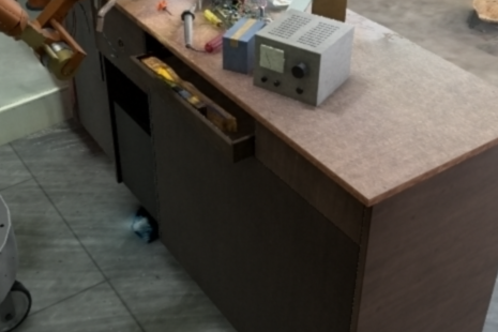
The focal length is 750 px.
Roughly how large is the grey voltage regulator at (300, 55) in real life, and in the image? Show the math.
Physical span ≈ 22.7 cm
Endpoints: (254, 43), (350, 70)
Span in the image = √((350 − 254)² + (70 − 43)²) = 100 px
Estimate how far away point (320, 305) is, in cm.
162.4
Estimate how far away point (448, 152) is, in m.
1.42
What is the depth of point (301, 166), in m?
1.51
